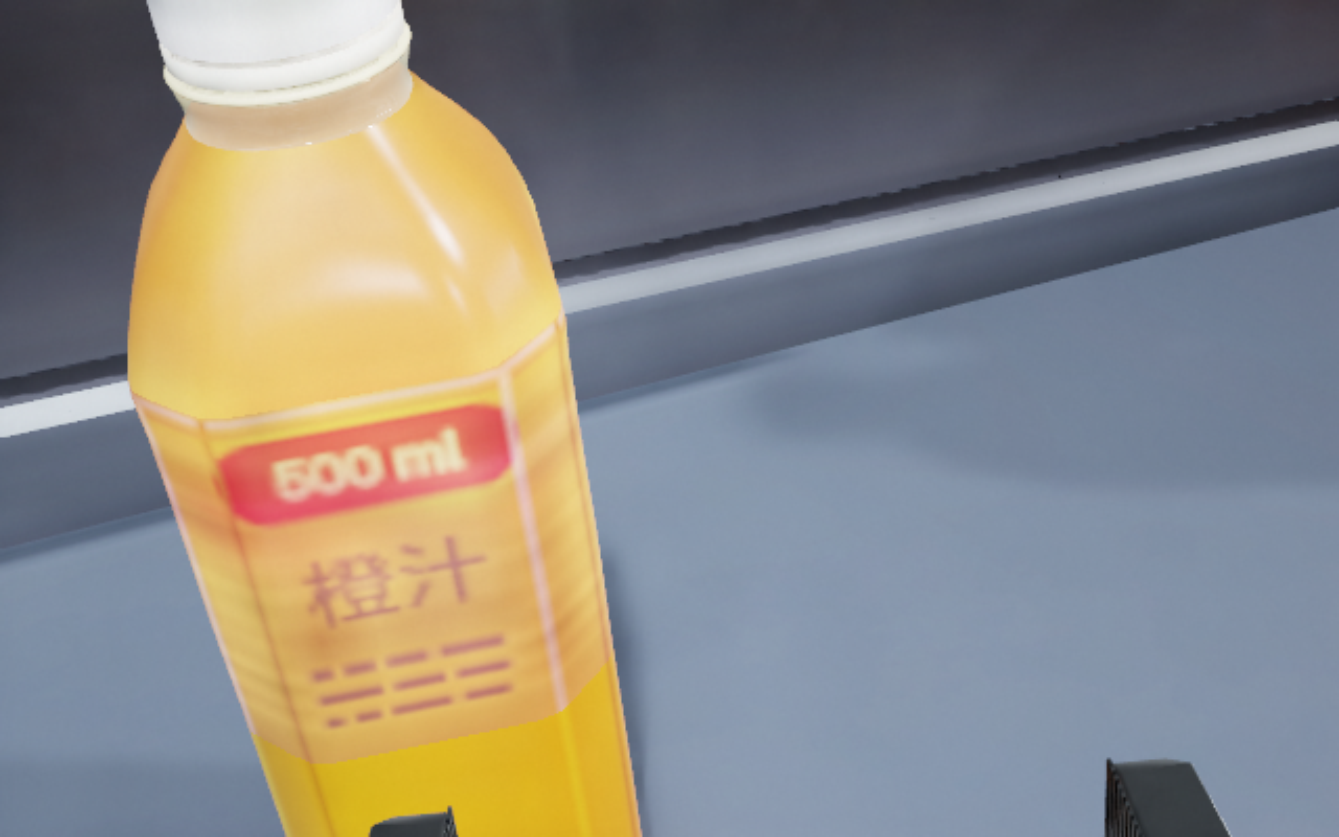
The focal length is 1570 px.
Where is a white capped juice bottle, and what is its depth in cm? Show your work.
Position in the image: (369, 350)
Endpoints: (163, 482), (579, 420)
Size in the image = √((579 - 163)² + (482 - 420)²) = 421 px
True size ≈ 6.0 cm
Depth = focal length × true size / size in the image = 1570 × 6.0 / 421 = 22.4 cm
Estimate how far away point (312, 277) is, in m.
0.206
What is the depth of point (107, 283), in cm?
39.9
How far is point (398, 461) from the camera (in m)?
0.218
